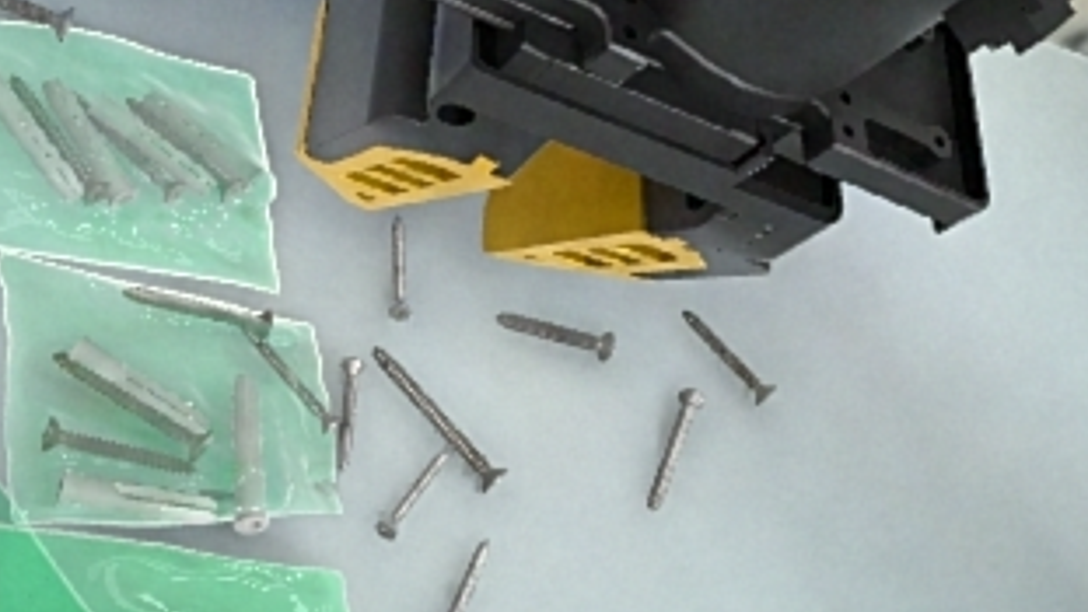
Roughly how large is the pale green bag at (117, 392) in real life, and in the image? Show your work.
True size ≈ 5.9 cm
Opposite edges: (3, 389), (328, 399)
Size in pixels = √((328 - 3)² + (399 - 389)²) = 325 px
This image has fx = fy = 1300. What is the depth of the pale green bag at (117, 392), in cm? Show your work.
Distance from the camera = focal length × true size / size in pixels = 1300 × 5.9 / 325 = 23.6 cm
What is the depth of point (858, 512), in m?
0.32
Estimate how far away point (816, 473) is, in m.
0.32
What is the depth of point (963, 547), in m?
0.34
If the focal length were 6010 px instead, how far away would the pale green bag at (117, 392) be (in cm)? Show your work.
Distance from the camera = focal length × true size / size in pixels = 6010 × 5.9 / 325 = 109.1 cm
